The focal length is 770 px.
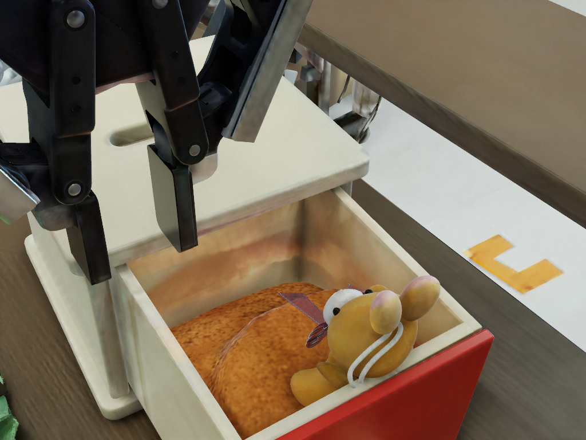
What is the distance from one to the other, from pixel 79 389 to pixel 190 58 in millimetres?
224

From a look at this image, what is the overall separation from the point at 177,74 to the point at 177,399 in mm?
136

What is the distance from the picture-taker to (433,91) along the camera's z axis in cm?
38.0

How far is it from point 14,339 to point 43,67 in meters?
0.244

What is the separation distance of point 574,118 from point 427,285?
14.9cm

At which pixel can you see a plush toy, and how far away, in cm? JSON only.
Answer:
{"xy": [383, 340], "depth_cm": 27.7}

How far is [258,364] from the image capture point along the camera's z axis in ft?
1.070

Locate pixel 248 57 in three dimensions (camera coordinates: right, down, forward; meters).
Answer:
(-0.015, -0.054, 0.256)

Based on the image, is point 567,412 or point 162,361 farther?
point 567,412

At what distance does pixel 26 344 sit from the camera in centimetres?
41.8

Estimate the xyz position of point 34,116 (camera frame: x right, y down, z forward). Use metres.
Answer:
(-0.080, -0.032, 0.240)

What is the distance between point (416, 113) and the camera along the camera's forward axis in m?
0.387

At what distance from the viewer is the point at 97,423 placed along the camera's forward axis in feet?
1.245

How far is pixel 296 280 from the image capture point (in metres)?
0.432

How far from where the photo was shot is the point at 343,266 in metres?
0.381

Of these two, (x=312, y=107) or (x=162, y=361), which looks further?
(x=312, y=107)

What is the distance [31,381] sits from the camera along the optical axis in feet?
1.308

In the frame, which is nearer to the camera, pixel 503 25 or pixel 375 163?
pixel 503 25
